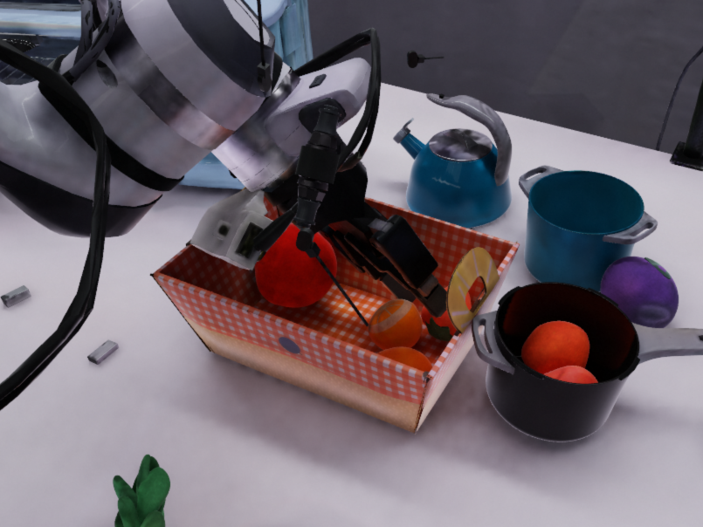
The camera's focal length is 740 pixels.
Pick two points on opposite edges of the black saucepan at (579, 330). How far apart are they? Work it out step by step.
Real span: about 11.3 cm
Endpoints: (547, 281), (620, 394)
Span in pixels = sqrt((620 - 547)^2 + (394 - 281)^2) = 135 px
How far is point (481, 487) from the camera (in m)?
0.57
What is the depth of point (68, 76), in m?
0.41
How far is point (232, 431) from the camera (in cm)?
61.7
